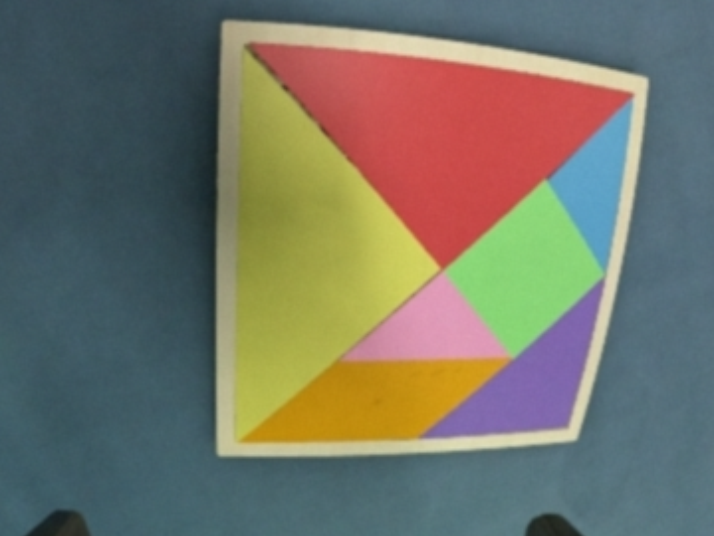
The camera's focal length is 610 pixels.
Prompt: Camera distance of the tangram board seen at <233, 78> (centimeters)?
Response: 15.1 cm.

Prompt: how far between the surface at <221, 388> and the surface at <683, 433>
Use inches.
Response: 8.0 in.

